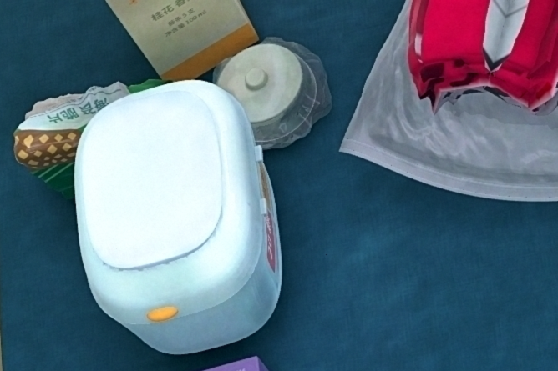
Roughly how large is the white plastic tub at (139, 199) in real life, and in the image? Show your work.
Physical size: about 17.1 cm
Edge pixels: (143, 90), (208, 349)
Size in pixels = sqrt((208 - 143)^2 + (349 - 90)^2) = 267 px
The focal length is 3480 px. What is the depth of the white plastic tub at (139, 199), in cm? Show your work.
Distance = focal length * physical size / size in pixels = 3480 * 17.1 / 267 = 222.9 cm
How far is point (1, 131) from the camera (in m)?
2.417
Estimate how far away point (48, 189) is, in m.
2.379
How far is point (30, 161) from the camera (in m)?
2.294
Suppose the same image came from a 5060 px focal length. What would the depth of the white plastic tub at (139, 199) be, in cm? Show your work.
Distance = focal length * physical size / size in pixels = 5060 * 17.1 / 267 = 324.1 cm
